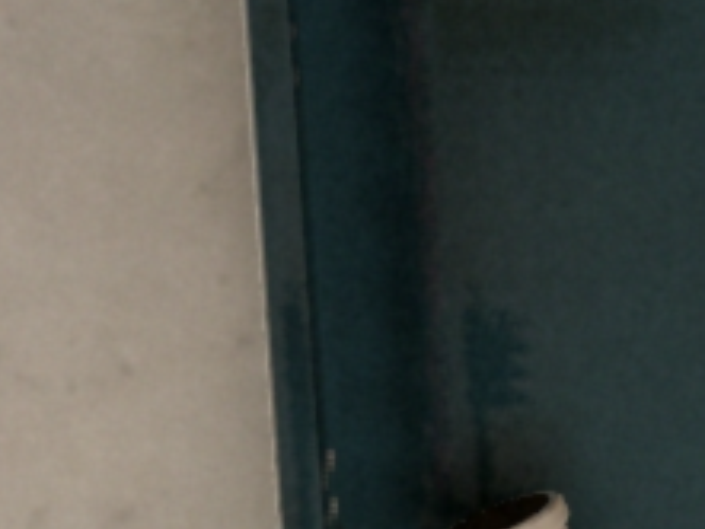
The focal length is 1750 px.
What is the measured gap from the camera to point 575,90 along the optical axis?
243mm

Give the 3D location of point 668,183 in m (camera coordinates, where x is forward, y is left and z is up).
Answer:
(0.242, -0.043, 0.011)

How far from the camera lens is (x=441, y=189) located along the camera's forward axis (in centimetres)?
24.2

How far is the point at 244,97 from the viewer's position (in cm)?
24.6

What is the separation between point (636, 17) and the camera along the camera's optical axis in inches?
9.57

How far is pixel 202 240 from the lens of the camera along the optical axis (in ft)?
0.81

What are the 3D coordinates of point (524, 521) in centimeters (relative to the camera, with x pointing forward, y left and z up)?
(22.3, -2.2, -3.3)

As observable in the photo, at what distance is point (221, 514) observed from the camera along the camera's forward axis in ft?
0.80

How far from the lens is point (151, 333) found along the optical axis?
0.24m

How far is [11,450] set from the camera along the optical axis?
244 millimetres

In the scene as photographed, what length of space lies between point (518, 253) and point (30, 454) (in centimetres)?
7.4

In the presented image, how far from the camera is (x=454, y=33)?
0.24m

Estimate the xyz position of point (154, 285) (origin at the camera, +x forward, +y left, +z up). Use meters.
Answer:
(0.245, 0.028, -0.003)
